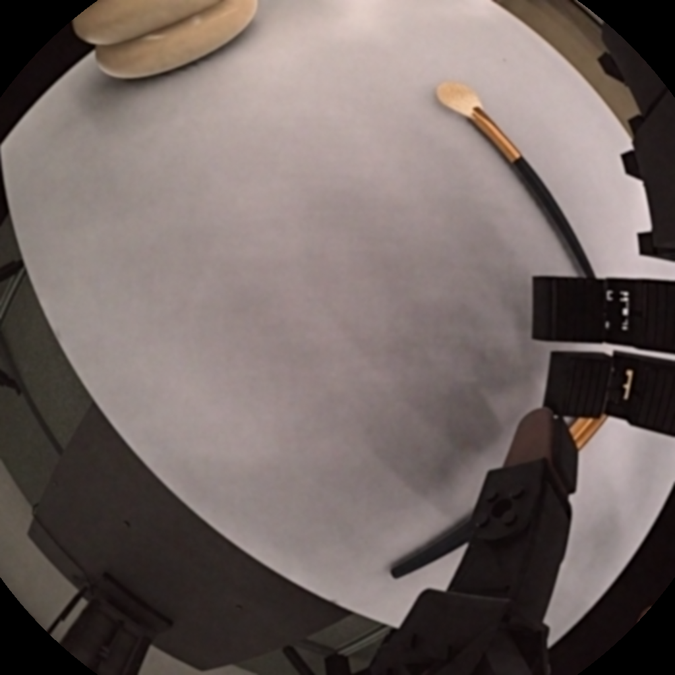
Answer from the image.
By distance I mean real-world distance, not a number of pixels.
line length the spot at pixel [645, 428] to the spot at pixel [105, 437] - 0.503 m.
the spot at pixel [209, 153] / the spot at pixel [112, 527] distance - 0.525 m.
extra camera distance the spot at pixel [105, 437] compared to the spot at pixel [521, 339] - 0.176 m.
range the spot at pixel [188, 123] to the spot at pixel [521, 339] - 0.183 m.
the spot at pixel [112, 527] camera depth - 0.282 m.
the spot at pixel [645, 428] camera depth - 0.056 m.
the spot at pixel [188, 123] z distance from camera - 0.093 m.
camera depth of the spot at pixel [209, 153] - 0.095 m.
